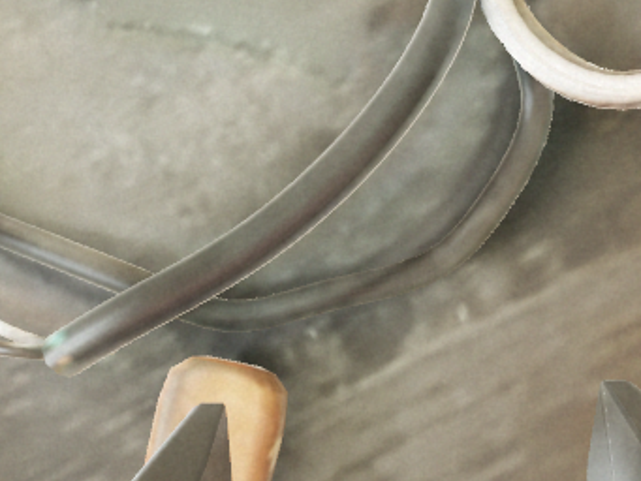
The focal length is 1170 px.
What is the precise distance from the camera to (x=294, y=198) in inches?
7.36

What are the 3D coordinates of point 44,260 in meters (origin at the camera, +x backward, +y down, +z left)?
(-0.235, 0.004, 0.055)

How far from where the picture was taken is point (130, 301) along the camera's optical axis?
0.19 m

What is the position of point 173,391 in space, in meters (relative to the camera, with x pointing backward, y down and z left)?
(-0.220, 0.028, 0.027)

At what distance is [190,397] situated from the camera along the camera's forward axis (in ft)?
0.72

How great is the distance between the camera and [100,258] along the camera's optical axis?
0.23 meters

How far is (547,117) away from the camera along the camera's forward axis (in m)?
0.23

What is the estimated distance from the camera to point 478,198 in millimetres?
228

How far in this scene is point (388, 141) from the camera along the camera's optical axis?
0.617 feet

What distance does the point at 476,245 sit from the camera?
8.98 inches

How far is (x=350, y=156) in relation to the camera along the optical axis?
0.612 ft

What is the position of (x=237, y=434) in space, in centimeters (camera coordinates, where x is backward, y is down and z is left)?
(-21.8, 3.6, 1.5)

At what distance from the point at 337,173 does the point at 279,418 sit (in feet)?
0.19
